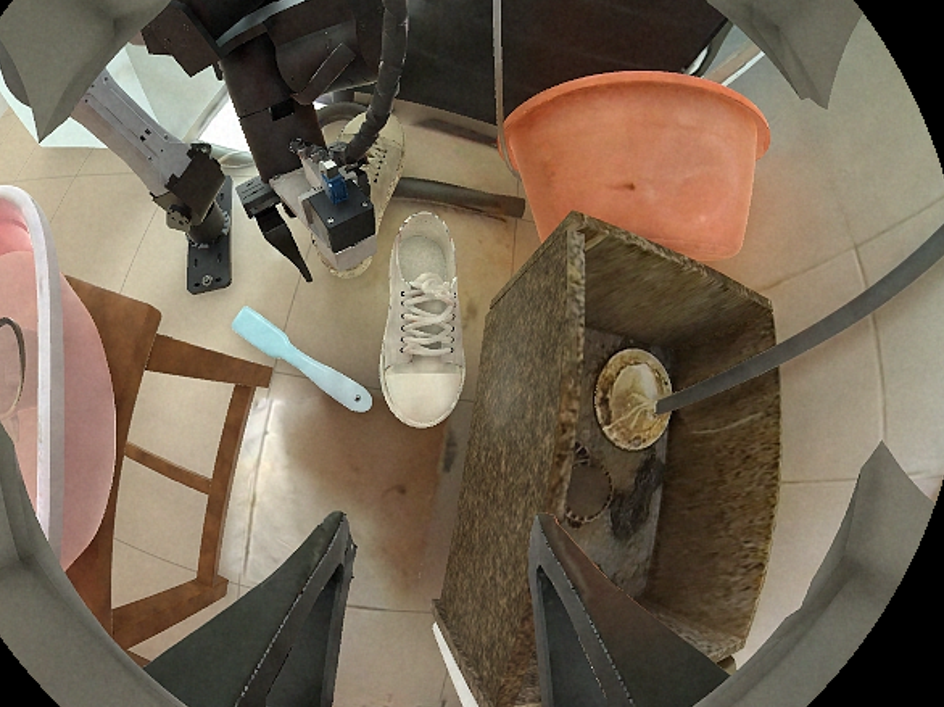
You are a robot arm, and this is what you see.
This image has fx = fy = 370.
I wonder which is closer to the gripper fingertips, the white sneaker at (419,322) or the light blue scrub brush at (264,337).

white sneaker

What distance separates the spot at (451,376) from the camera, in millimeters? Leave out the unit.

424

I want to point straight at the spot at (590,205). In my camera view, up or down?

up

Give the end-effector-frame move to the spot at (661,242), all three parts. Measure in millimeters. Leave out the unit. Use signs: + is right and up and forward.

222, 45, 267

How much reach is still needed along the approach axis to get level with the spot at (590,205), in millimeters? Leave out the unit.

308

